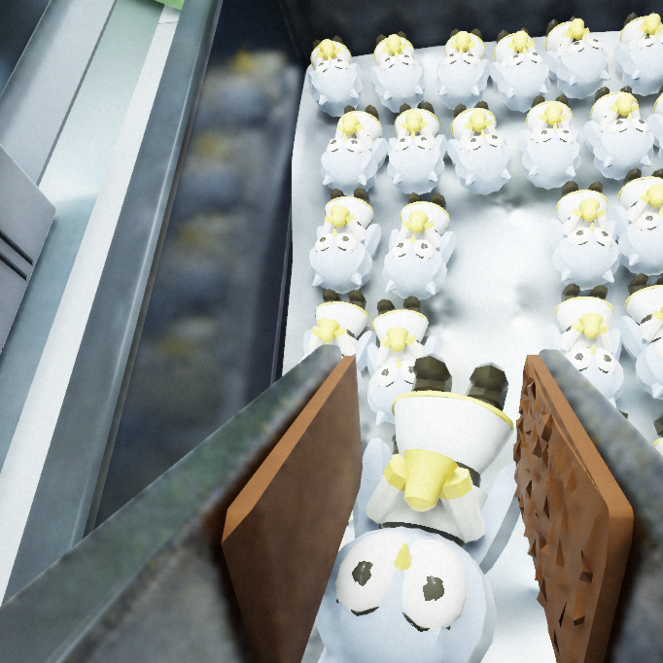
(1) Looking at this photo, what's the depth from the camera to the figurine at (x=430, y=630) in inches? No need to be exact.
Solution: 2 in
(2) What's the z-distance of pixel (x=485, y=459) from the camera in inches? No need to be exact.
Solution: 3 in
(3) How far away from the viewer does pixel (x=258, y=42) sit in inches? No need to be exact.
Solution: 11 in
